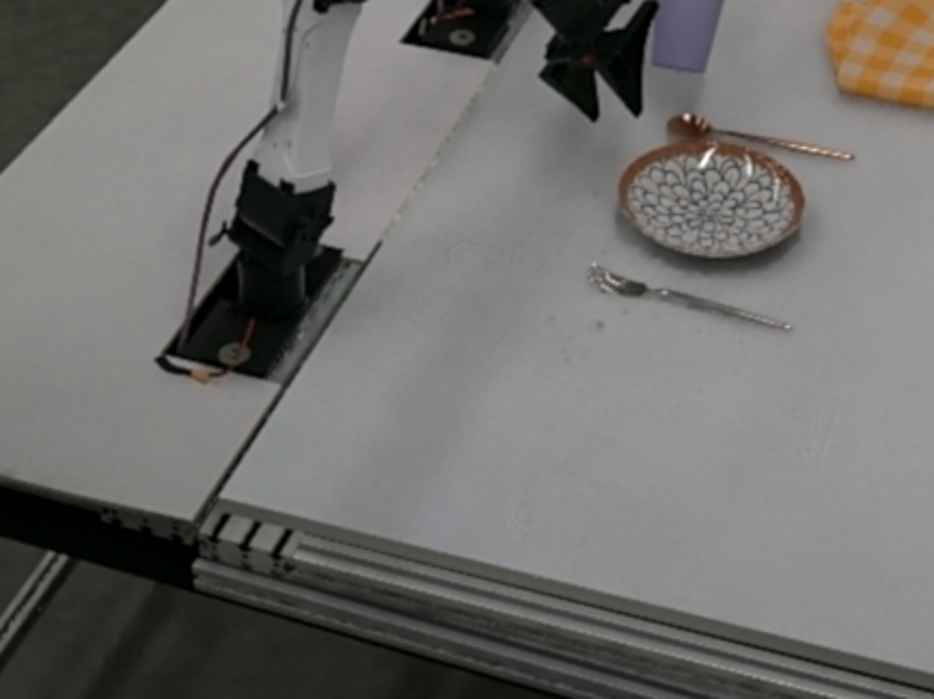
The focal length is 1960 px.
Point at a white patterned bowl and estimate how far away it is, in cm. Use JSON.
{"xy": [684, 201], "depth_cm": 211.1}
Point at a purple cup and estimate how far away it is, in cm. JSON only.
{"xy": [687, 9], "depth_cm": 218.2}
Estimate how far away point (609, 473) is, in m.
1.777
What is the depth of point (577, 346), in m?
1.921
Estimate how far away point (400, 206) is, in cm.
209.4
